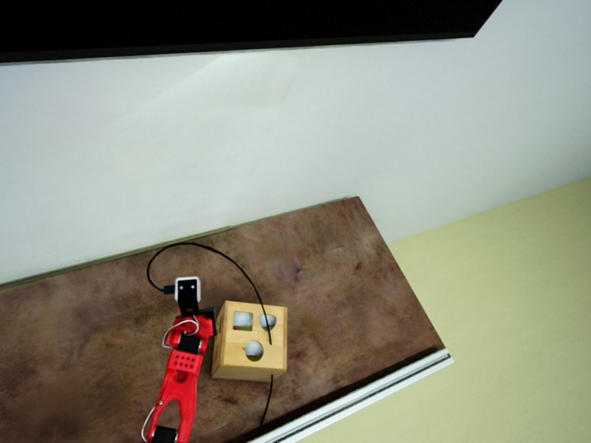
**Question:** What depth does the camera see the point at 205,81 at? [inches] Answer in JSON.
**Answer:** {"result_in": 25.3}

**Question:** Along the optical axis, what's the offset from the point at 358,14 to the point at 378,133? [inches] Answer in JSON.
**Answer:** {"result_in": 17.3}

**Question:** How much distance lies between the point at 358,14 and the point at 464,154, point to point? [inches] Answer in JSON.
**Answer:** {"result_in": 39.5}

**Question:** Give me the range from the camera to the point at 120,262. [inches] Answer in JSON.
**Answer:** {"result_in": 38.6}

